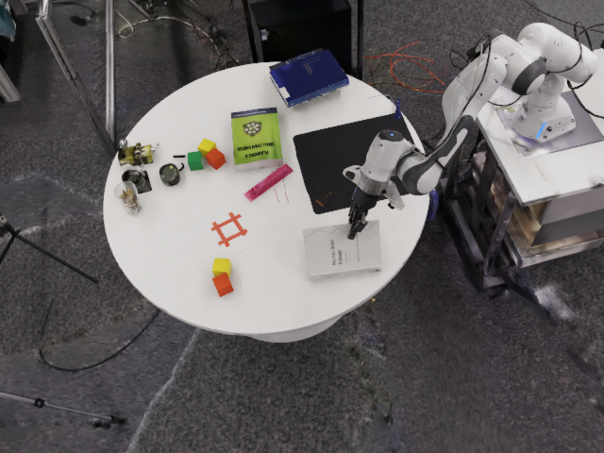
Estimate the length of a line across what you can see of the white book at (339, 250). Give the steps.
Real span ~ 23.4 cm
Edge pixels: (306, 255), (380, 245)
Span in pixels = sqrt((380 - 306)**2 + (255 - 245)**2) = 75 px
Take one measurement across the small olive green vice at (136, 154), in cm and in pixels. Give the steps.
Real span ~ 13.2 cm
Edge pixels: (118, 152), (153, 157)
Span in pixels = sqrt((153 - 118)**2 + (157 - 152)**2) = 35 px
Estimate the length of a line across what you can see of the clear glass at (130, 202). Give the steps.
Real span ~ 12.7 cm
Edge pixels: (121, 182), (136, 213)
Span in pixels = sqrt((136 - 121)**2 + (213 - 182)**2) = 34 px
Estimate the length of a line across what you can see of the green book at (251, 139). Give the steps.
Real span ~ 17.6 cm
Edge pixels: (233, 141), (280, 136)
Span in pixels = sqrt((280 - 233)**2 + (141 - 136)**2) = 47 px
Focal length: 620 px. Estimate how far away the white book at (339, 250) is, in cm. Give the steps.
Distance from the camera = focal length * real span / span in pixels = 620 * 23.4 / 75 = 193.4 cm
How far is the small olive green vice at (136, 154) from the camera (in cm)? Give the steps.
Distance from the camera = focal length * real span / span in pixels = 620 * 13.2 / 35 = 233.8 cm
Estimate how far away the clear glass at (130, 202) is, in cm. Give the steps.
Distance from the camera = focal length * real span / span in pixels = 620 * 12.7 / 34 = 231.6 cm
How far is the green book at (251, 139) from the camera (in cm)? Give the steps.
Distance from the camera = focal length * real span / span in pixels = 620 * 17.6 / 47 = 232.2 cm
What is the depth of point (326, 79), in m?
2.380
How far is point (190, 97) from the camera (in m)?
2.499
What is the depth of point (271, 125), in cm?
233.3
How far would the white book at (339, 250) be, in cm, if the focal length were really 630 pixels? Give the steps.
Distance from the camera = focal length * real span / span in pixels = 630 * 23.4 / 75 = 196.6 cm
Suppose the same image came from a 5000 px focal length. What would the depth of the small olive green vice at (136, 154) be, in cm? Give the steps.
Distance from the camera = focal length * real span / span in pixels = 5000 * 13.2 / 35 = 1885.7 cm
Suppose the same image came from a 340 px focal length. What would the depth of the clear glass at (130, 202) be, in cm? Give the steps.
Distance from the camera = focal length * real span / span in pixels = 340 * 12.7 / 34 = 127.0 cm
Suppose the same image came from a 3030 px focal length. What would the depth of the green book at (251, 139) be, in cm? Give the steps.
Distance from the camera = focal length * real span / span in pixels = 3030 * 17.6 / 47 = 1134.6 cm
